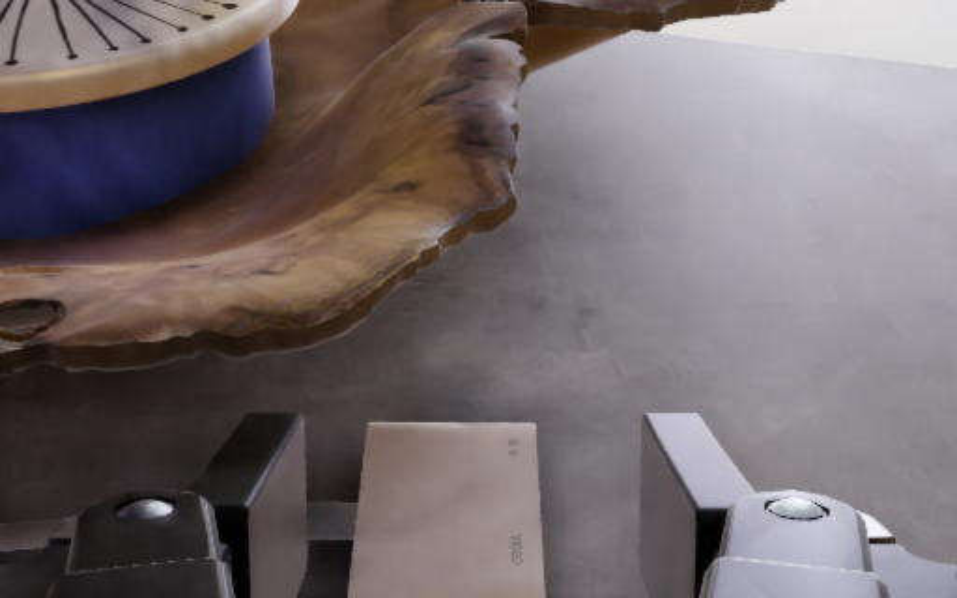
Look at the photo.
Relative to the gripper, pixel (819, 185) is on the right.
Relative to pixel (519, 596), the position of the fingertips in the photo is higher.
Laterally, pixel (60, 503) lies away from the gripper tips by 63 mm left.
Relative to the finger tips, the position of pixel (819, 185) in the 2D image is higher.
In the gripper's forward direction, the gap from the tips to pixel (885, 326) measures 67 mm.
